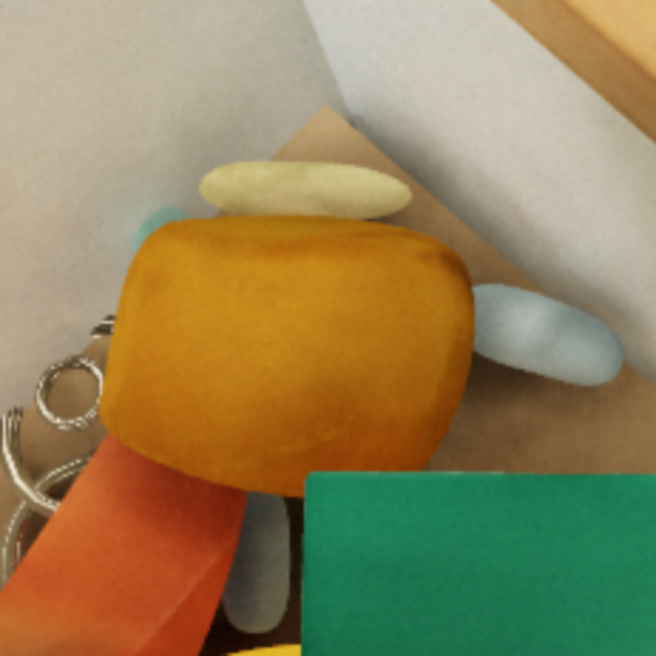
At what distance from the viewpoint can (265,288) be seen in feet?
0.57

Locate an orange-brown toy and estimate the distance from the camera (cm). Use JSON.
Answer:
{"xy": [239, 308], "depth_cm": 17.3}

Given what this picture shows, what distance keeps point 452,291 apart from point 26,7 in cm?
5.5

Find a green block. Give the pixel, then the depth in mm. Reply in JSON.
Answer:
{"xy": [563, 623], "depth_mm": 104}

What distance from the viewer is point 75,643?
179 mm

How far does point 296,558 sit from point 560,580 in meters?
0.10

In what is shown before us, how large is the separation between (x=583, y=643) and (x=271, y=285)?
0.255 feet

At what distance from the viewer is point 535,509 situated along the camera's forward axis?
0.345 feet

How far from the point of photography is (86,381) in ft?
0.72

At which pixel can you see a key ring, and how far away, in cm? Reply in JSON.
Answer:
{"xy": [12, 435], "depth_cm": 21.6}

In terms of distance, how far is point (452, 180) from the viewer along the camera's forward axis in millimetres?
207

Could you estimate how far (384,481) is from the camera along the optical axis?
0.11 meters

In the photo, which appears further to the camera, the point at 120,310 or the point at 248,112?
the point at 248,112

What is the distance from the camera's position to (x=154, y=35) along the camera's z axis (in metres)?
0.18

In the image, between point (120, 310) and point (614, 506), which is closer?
point (614, 506)

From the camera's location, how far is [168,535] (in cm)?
18.9

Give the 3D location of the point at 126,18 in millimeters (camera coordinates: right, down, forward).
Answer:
(-21, -33, 174)

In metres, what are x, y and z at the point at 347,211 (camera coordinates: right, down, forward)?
(0.002, -0.014, 0.190)

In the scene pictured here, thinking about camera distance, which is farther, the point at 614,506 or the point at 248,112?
the point at 248,112

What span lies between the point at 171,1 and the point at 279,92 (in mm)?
34
